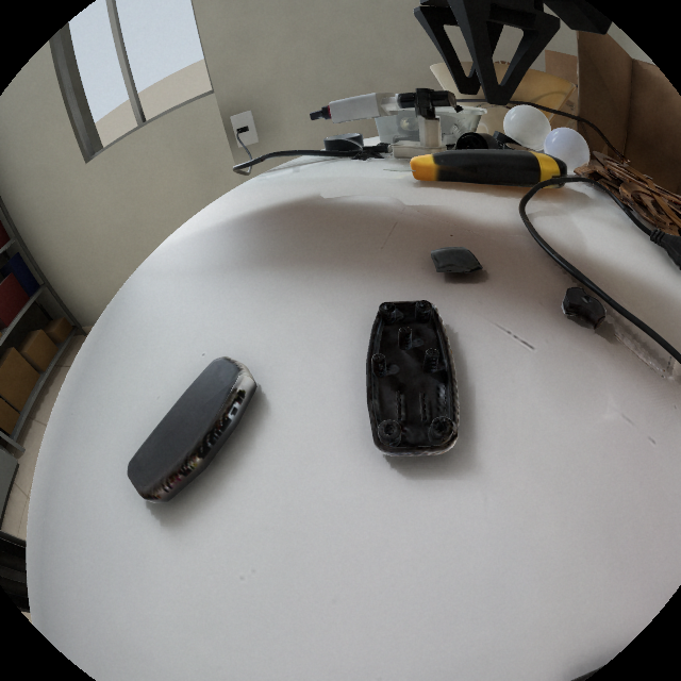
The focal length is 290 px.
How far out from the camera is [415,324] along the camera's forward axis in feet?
0.29

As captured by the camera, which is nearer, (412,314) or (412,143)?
(412,314)

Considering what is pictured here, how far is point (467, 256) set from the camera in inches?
4.14

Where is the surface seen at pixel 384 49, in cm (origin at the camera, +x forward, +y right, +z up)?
(51.2, 12.5, 82.2)

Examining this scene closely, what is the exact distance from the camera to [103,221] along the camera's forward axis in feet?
3.11

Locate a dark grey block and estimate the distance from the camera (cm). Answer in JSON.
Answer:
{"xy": [225, 398], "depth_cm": 7.3}

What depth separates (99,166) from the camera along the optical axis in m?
0.74

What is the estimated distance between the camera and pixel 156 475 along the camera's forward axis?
2.29 inches

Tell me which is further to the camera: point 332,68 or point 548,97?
point 332,68

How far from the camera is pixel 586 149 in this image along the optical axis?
0.550 ft

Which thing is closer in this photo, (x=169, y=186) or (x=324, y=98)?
(x=324, y=98)

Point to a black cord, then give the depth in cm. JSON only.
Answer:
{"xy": [643, 326], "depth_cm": 6.3}

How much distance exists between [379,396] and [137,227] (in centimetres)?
138.1

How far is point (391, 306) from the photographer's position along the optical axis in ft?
0.29

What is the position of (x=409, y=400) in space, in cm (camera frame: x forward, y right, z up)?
(7.1, 1.7, -1.5)

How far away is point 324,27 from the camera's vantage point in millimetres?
465

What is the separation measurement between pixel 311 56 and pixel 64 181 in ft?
4.04

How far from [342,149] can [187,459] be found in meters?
0.34

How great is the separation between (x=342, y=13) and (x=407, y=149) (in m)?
0.76
